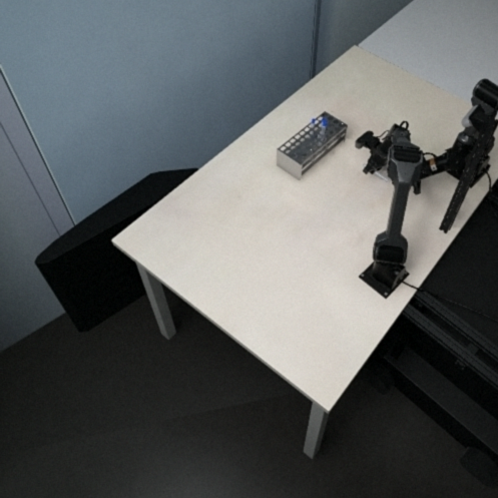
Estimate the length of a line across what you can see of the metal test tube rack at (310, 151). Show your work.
Physical span ≈ 29.1 cm
Edges: (282, 169), (339, 120)
Span in the image = √((339 − 282)² + (169 − 120)²) = 75 px
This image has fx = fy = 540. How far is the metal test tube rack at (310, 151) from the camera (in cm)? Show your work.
Distance = focal length × physical span ÷ span in the image = 540 × 29.1 ÷ 75 = 209.5 cm
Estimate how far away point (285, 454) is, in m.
2.04
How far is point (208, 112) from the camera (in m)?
2.32
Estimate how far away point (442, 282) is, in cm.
175.1
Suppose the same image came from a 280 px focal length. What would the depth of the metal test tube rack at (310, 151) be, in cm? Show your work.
Distance = focal length × physical span ÷ span in the image = 280 × 29.1 ÷ 75 = 108.6 cm
